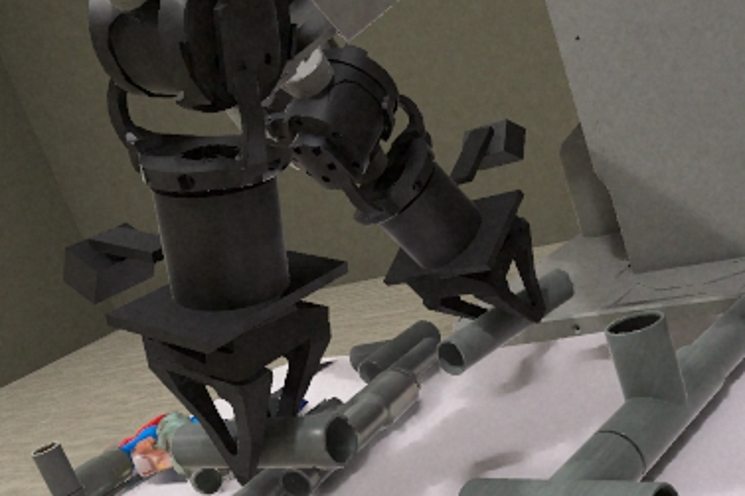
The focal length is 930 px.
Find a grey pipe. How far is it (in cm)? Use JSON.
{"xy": [491, 336], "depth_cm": 66.8}
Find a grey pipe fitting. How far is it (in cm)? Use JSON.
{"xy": [641, 348], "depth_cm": 46.8}
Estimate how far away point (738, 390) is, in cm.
52.6
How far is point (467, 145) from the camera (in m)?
0.686
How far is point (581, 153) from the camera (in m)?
1.060
